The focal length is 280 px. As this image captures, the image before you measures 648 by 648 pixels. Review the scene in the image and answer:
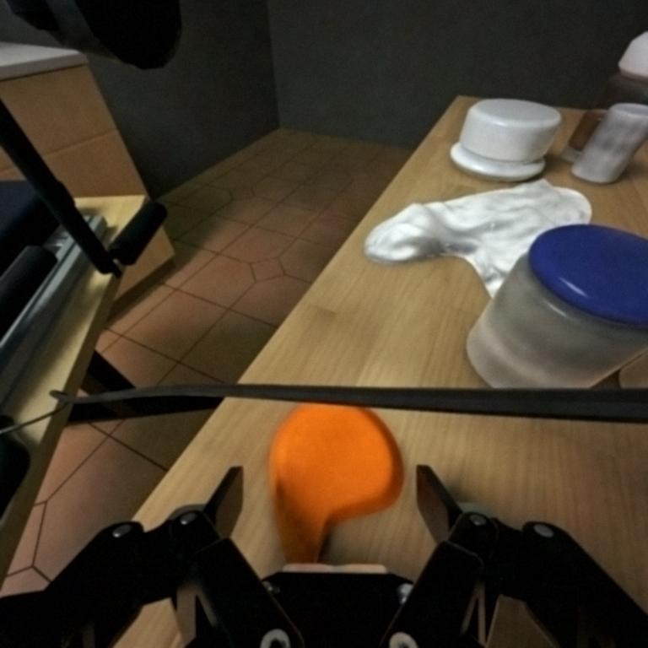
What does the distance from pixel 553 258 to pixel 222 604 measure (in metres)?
0.19

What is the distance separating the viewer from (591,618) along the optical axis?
0.07 metres

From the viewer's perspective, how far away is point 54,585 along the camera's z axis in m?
0.07

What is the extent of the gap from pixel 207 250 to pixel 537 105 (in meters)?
1.77

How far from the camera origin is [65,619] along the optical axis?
0.07m

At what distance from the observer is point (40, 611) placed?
0.07 meters

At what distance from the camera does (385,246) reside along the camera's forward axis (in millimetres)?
305

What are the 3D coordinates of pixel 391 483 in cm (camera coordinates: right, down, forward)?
(3.8, 8.9, 15.9)

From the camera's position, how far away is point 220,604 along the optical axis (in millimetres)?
64

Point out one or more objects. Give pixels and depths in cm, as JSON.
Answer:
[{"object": "white container", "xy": [522, 144], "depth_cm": 38.9}]

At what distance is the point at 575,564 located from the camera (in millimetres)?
79

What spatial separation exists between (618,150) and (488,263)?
310 millimetres

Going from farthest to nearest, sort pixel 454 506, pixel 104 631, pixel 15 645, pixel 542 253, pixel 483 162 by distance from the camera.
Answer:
1. pixel 483 162
2. pixel 542 253
3. pixel 454 506
4. pixel 104 631
5. pixel 15 645

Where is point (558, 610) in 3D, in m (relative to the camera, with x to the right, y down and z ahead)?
(0.072, 0.088, 0.087)

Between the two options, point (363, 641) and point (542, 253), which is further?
point (542, 253)

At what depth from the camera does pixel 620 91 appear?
0.54 m

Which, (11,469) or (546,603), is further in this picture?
(11,469)

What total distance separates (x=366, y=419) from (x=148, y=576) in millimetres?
127
